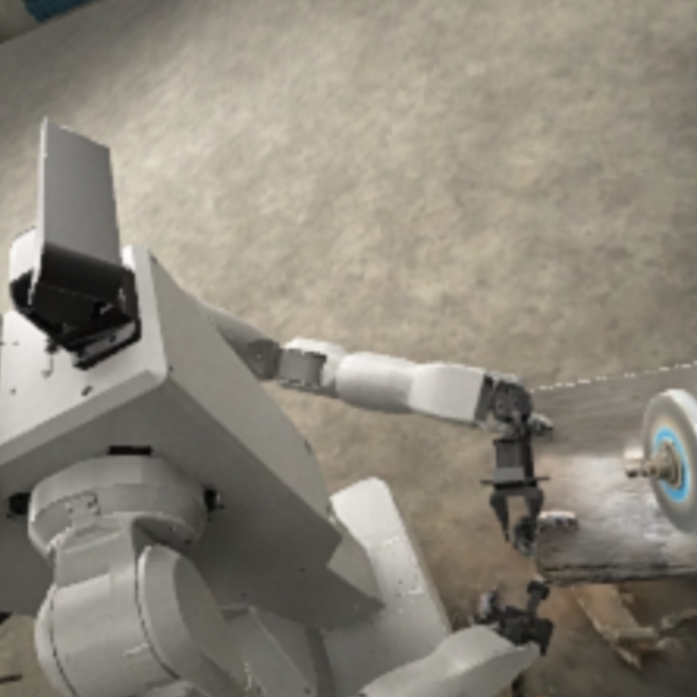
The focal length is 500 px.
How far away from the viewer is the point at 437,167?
7.805ft

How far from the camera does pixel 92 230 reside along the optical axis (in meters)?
0.36

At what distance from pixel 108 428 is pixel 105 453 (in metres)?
0.04

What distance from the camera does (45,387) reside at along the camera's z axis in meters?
0.43

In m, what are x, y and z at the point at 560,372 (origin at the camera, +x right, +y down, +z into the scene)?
(0.658, 0.112, 1.541)

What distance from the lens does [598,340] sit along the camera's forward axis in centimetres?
157.0

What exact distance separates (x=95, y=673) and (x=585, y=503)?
2.552 feet

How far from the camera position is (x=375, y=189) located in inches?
95.85

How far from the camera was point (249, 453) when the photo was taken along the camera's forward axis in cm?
49.2

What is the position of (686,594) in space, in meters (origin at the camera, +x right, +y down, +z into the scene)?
(0.808, 0.598, 1.031)

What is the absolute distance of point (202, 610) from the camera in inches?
16.04

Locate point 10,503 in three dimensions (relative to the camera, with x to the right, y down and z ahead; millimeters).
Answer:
(-307, 151, 439)

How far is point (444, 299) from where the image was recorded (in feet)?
6.21

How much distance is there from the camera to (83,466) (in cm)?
42.6
